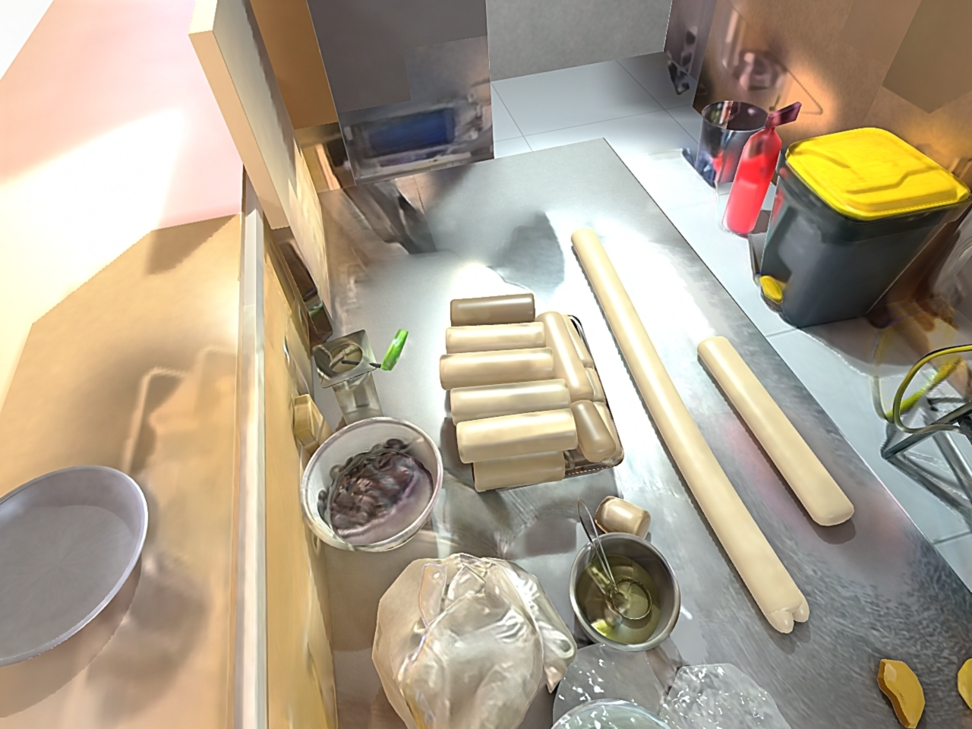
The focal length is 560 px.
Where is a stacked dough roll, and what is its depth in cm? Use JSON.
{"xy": [509, 439], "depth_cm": 73.8}
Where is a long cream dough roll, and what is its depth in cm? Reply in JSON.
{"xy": [706, 472], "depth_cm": 79.1}
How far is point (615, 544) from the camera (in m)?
0.71
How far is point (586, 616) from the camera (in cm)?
68.5
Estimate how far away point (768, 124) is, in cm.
205.9
